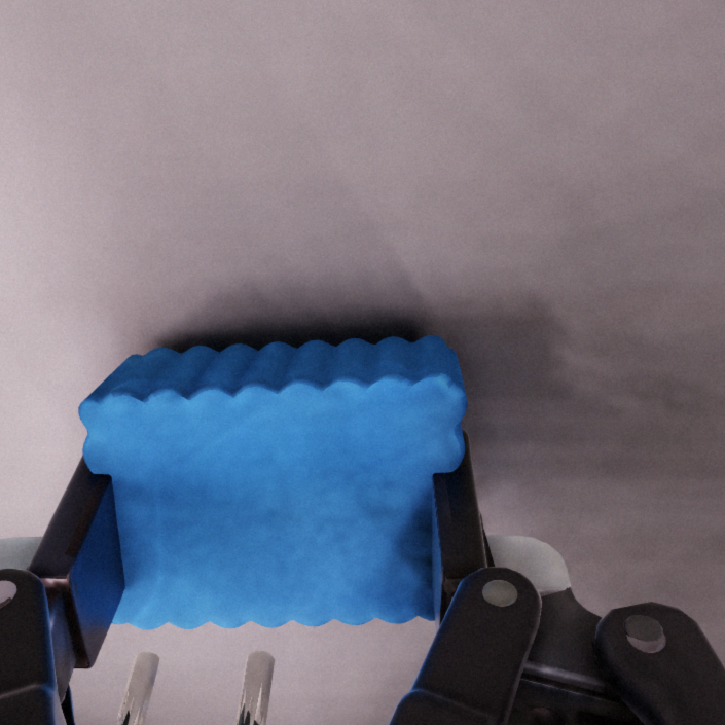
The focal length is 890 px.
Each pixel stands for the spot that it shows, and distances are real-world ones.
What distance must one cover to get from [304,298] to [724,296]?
0.082 m

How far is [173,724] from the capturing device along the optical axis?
0.214 m

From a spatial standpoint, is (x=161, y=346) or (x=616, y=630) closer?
(x=616, y=630)

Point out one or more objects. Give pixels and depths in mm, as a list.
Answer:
- bright blue sponge [265,495]: 150 mm

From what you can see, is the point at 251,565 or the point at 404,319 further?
the point at 404,319

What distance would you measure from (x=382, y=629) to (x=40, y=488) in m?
0.080

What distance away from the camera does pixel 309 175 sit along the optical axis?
166mm

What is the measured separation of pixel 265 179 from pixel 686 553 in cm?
11.9

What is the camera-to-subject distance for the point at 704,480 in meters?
0.186

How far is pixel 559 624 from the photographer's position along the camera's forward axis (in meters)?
0.124

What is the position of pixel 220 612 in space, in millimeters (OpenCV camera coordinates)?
(-25, 43, 159)

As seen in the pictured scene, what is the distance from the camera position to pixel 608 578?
19.6cm

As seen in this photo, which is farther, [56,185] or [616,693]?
[56,185]

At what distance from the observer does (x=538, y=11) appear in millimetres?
154

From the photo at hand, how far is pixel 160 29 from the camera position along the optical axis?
15.7cm

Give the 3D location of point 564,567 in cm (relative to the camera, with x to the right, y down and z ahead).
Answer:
(3.0, 3.1, 13.4)

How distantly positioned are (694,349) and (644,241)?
0.025 m

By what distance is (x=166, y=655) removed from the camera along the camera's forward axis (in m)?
0.207
